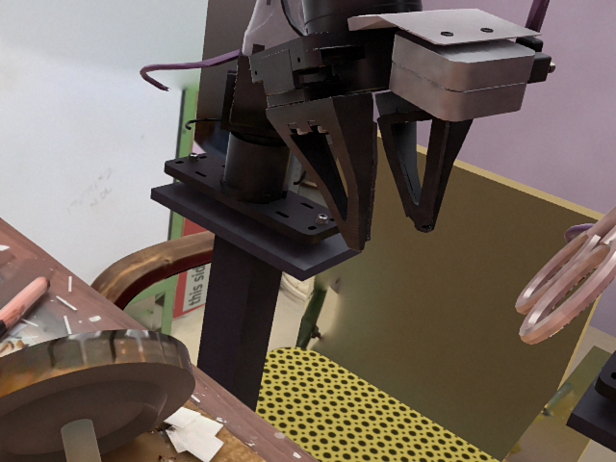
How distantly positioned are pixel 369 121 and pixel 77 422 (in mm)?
211

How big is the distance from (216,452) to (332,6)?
0.880 feet

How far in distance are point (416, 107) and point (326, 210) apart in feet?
1.082

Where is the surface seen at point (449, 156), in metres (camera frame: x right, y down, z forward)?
(0.070, -0.037, 0.331)

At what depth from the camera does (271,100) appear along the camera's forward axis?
0.333m

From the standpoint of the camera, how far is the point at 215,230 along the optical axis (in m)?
0.670

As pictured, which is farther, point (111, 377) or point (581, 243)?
point (111, 377)

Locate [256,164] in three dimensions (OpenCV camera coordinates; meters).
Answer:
(-0.049, -0.064, 0.636)

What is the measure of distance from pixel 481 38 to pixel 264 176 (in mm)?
407

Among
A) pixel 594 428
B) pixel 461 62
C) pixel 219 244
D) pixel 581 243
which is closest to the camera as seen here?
pixel 581 243

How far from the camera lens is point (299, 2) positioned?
0.565 meters

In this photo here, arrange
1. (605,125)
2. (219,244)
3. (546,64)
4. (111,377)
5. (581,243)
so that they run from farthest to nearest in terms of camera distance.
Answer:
1. (605,125)
2. (219,244)
3. (111,377)
4. (546,64)
5. (581,243)

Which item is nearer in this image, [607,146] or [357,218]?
[357,218]

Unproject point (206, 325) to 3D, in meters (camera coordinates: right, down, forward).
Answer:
(-0.114, 0.106, 0.750)

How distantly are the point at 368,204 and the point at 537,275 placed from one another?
0.162 m

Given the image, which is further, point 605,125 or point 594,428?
point 605,125

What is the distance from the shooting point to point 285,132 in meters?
0.335

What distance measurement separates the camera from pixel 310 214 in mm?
651

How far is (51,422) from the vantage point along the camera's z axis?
1.090 feet

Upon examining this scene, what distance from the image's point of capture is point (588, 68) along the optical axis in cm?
208.8

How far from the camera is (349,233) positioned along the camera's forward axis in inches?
13.04

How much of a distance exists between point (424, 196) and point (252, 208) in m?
0.316

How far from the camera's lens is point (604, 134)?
6.904 ft
